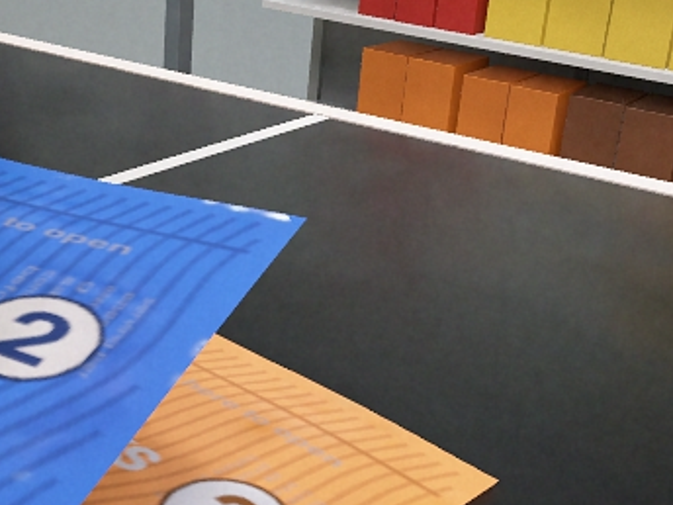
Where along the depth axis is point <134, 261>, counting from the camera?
Approximately 7.3 in.
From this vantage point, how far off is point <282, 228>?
Approximately 7.6 in.
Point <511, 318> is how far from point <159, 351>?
Approximately 6.5 in.
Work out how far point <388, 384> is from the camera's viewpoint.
Approximately 10.5 in.
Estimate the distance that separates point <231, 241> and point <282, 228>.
Approximately 0.4 in.
